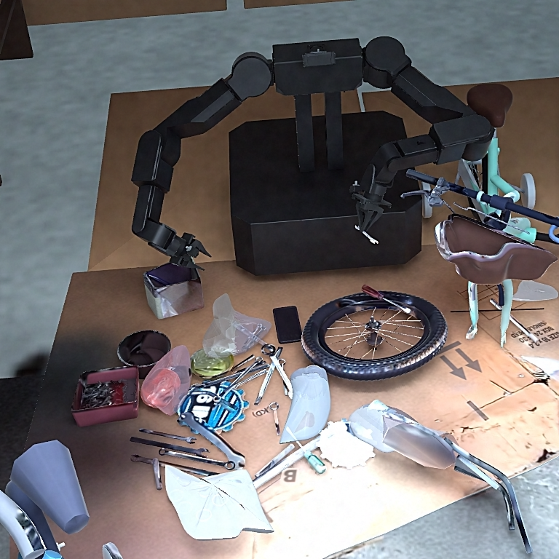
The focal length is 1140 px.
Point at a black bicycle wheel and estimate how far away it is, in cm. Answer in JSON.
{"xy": [413, 361], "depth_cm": 322.9}
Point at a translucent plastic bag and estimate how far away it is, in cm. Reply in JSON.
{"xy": [231, 508], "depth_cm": 290.3}
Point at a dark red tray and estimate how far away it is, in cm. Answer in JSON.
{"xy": [127, 413], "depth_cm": 325.6}
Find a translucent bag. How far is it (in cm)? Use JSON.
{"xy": [231, 338], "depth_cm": 343.5}
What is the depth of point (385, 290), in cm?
356.7
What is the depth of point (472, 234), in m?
3.187
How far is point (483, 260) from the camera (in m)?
3.035
